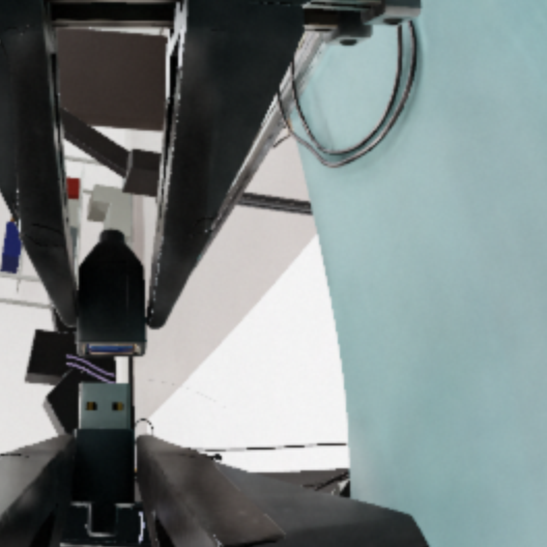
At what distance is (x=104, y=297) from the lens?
14.7cm

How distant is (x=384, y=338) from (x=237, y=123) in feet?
1.253

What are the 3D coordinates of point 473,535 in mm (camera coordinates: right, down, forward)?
(137, 172, 359)

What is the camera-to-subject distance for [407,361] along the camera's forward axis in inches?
17.84

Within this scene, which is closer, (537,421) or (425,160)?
(537,421)

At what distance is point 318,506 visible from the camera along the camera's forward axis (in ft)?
0.260

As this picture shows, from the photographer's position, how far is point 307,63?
2.023 ft

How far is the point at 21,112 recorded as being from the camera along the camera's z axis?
0.366 ft

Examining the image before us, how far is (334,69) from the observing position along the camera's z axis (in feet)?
1.935

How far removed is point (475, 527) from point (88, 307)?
0.323 meters

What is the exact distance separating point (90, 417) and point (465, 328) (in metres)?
0.317

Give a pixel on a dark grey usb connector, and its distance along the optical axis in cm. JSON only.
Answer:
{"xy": [106, 284], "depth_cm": 14.9}

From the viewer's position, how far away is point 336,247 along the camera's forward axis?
0.567 metres

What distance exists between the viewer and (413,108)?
18.42 inches

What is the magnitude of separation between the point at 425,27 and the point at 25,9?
0.416 metres

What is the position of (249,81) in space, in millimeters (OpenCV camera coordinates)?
(-4, -40, 120)
